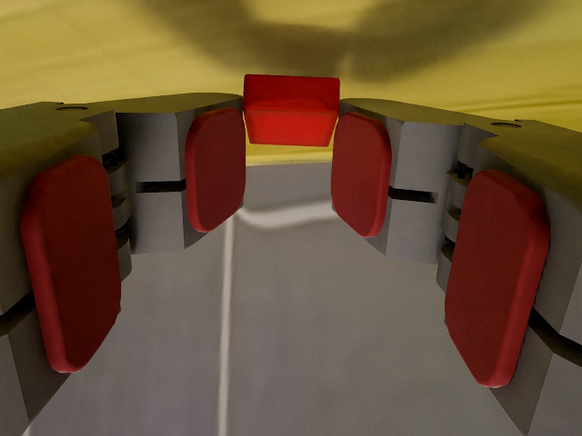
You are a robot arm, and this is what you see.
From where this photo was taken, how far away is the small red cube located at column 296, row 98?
The camera is 12.8 cm from the small red cube located at column 296, row 98.
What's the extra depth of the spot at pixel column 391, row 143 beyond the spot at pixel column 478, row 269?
Around 3.6 cm, I think.
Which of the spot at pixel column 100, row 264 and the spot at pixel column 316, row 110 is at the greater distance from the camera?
The spot at pixel column 316, row 110, by depth.
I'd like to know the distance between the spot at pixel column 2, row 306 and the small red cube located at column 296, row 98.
Looks like 9.6 cm.
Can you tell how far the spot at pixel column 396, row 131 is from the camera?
10.1 cm from the camera.
